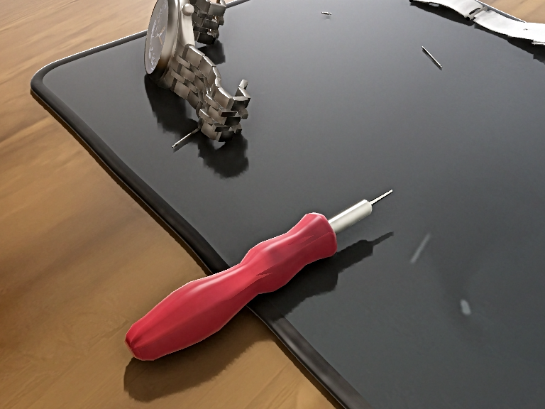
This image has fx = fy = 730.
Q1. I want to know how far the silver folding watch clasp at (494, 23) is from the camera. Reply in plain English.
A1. The silver folding watch clasp at (494, 23) sits about 0.356 m away.

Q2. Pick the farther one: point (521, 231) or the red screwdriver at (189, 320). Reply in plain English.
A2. Point (521, 231) is the more distant one.

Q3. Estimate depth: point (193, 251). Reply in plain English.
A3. 0.244 m.

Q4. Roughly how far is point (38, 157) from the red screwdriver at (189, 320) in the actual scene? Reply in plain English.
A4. Straight line: 0.116 m.

